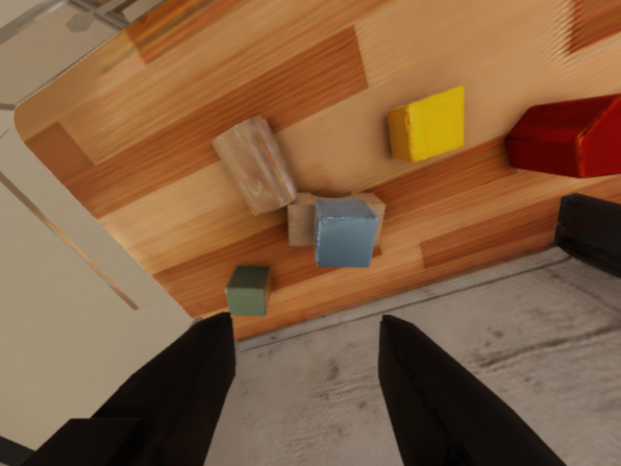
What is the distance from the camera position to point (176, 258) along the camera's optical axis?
17.3cm

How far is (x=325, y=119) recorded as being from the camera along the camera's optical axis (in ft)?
0.417

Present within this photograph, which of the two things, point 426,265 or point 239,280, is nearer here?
point 239,280

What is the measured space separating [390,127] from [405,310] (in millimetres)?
147

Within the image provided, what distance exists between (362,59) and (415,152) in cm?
6.3

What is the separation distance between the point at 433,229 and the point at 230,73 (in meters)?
0.180

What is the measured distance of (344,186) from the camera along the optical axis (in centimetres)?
14.6

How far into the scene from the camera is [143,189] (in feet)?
0.478

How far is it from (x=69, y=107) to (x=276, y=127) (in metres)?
0.131

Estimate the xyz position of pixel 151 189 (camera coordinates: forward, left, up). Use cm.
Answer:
(14.6, 11.8, 3.3)

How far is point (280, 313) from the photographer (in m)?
0.203

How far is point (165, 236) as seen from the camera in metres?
0.163

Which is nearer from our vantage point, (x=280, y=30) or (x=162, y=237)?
(x=280, y=30)

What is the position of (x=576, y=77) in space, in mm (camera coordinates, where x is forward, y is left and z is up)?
(119, -158, 92)

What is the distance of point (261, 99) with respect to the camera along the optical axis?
0.400 ft

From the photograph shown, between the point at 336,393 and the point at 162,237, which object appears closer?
the point at 336,393

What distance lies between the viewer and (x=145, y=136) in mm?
130
